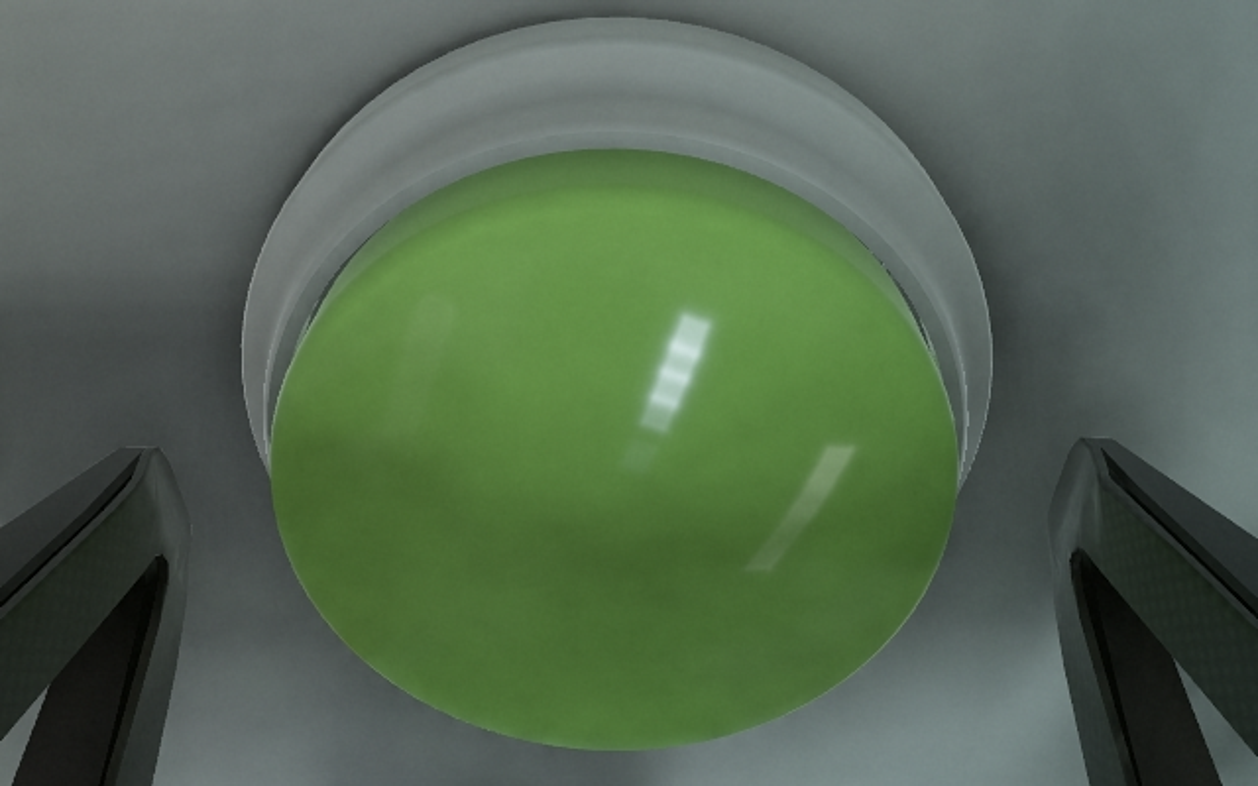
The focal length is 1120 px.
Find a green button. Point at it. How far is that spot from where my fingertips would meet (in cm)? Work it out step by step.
Where the fingertips would meet: at (624, 501), depth: about 12.3 cm
Green button: at (488, 366), depth: about 10.0 cm
Ahead = object depth - fingertip depth = 10.0 - 12.3 = -2.3 cm
Right of the fingertips: about -1.2 cm
Down from the fingertips: about -1.4 cm
Total distance = sqrt(ahead^2 + right^2 + down^2) = sqrt((-2.3)^2 + (-1.2)^2 + (-1.4)^2) = 2.9 cm
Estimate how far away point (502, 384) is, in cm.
10.0
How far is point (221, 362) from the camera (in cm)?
13.7
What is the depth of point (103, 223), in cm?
12.8
